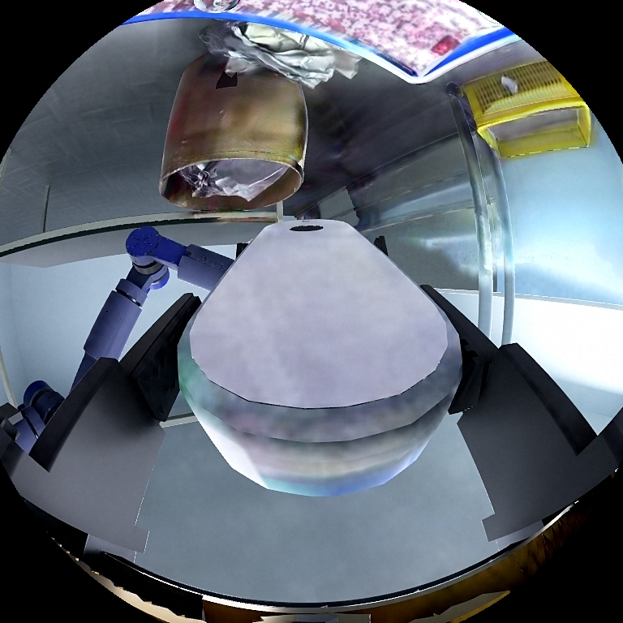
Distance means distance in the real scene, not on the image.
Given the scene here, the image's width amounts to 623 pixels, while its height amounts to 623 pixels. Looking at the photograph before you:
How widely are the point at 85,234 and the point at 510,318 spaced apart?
2.27 metres

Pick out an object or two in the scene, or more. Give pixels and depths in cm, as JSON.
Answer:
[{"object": "yellow plastic basket", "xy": [483, 107], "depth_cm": 60.5}]

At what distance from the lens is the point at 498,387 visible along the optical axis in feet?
0.11

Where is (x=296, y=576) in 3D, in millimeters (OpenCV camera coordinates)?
(-98, 1725, 844)

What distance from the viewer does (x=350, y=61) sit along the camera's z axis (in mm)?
498

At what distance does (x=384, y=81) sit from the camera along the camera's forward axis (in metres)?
0.76

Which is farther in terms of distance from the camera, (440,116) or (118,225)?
(440,116)

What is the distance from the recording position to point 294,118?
66.9cm

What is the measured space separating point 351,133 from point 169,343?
5.929 feet

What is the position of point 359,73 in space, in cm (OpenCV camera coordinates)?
(23.3, -115.0, 71.7)

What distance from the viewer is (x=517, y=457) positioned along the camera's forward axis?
2.4 cm

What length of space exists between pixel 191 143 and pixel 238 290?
0.83m

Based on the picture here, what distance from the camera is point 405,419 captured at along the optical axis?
28 millimetres

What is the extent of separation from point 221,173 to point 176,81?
0.62 metres

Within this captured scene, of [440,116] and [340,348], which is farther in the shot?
[440,116]

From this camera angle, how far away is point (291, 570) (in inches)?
35.07

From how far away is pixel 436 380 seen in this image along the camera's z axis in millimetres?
33

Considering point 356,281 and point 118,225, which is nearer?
point 356,281
